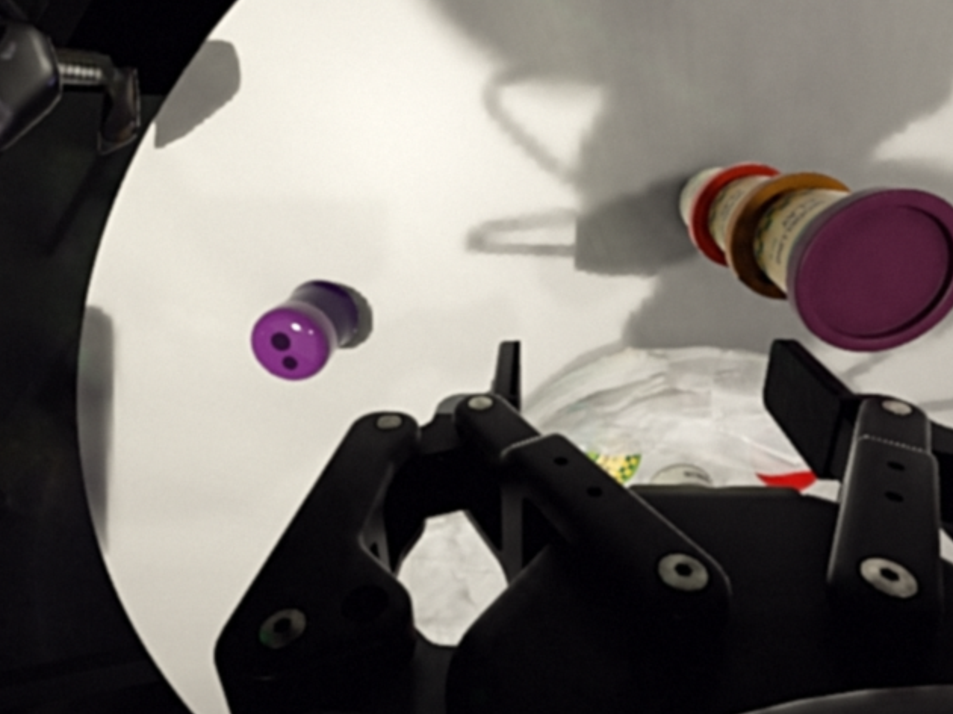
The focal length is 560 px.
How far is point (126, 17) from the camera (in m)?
0.45
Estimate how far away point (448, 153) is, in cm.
31.9
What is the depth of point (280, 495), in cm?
41.5
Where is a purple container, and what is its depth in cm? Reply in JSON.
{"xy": [307, 291], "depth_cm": 33.4}
